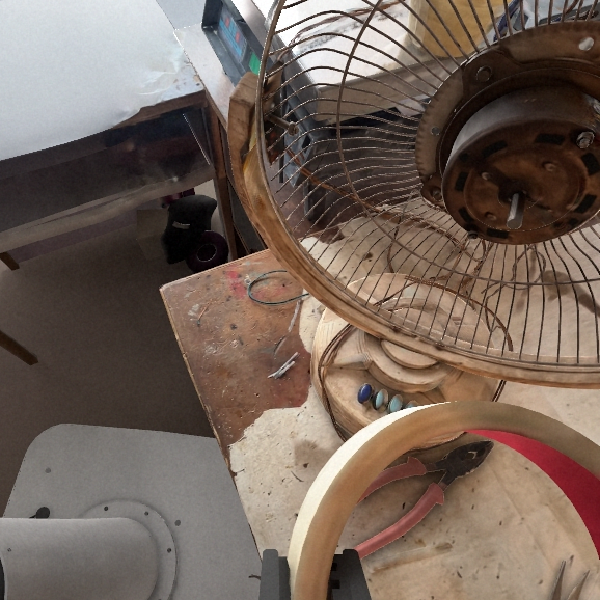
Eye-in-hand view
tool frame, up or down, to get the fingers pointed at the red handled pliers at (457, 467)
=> Down.
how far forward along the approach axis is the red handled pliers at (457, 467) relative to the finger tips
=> Around 27 cm.
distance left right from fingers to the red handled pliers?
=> 20 cm to the right.
